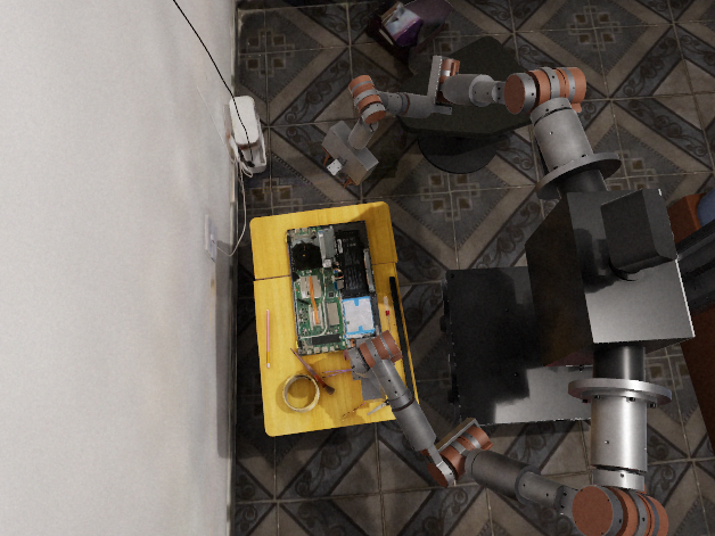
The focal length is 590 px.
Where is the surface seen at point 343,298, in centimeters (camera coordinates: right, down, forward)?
(-3.8, 8.3, 159.6)

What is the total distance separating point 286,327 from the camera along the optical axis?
5.176ft

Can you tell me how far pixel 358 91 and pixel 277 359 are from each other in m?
0.704

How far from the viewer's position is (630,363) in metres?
1.056

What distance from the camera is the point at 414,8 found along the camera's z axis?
2441 mm

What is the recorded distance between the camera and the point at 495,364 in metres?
1.739

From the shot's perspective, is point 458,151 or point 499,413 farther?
point 458,151

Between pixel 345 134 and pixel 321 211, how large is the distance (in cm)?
27.0

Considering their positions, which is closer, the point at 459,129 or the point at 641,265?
the point at 641,265

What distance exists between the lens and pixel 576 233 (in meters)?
1.072

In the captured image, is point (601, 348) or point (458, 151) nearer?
point (601, 348)

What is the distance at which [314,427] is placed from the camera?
4.917 feet

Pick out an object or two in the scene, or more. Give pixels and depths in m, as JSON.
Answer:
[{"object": "long black bar", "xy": [405, 365], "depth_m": 1.538}, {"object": "hard drive", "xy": [363, 311], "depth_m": 1.578}, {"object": "laptop battery", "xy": [354, 256], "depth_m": 1.621}]

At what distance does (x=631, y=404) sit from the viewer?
103.0 centimetres

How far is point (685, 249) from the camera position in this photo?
117.2cm

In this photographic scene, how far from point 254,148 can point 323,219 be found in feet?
2.067

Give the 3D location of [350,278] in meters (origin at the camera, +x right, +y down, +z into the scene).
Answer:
(-0.020, 0.028, 1.604)

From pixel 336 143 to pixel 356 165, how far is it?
0.077 meters
